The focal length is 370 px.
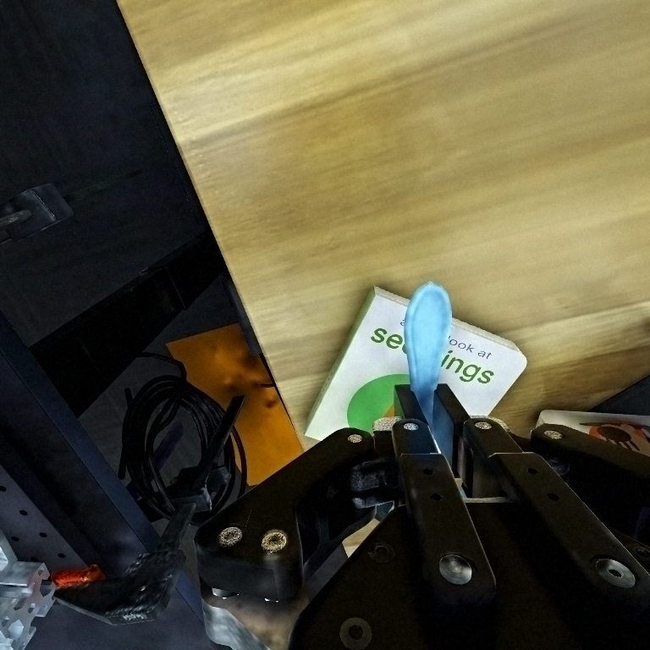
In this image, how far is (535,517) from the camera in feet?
0.247

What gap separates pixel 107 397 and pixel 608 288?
4.352 feet

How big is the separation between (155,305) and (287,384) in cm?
39.0

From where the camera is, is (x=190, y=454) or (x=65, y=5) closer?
(x=65, y=5)

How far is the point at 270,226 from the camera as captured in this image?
0.603 ft

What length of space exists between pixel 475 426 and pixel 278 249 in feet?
0.402

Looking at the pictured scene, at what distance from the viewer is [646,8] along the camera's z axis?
141 millimetres

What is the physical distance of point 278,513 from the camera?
3.31 inches

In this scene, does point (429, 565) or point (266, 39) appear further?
point (266, 39)

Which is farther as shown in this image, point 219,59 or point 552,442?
point 219,59

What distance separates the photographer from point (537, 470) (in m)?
0.088

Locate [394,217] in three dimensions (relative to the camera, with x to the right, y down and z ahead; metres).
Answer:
(0.033, -0.051, 0.179)

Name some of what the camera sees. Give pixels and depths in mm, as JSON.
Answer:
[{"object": "light blue spoon", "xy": [425, 357], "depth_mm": 152}]

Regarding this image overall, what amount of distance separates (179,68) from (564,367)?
9.57 inches

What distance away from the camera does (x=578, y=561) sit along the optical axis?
0.064m

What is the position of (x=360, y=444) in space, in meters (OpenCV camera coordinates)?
(0.010, 0.035, 0.110)

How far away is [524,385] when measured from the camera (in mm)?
219

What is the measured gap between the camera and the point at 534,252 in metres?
0.184
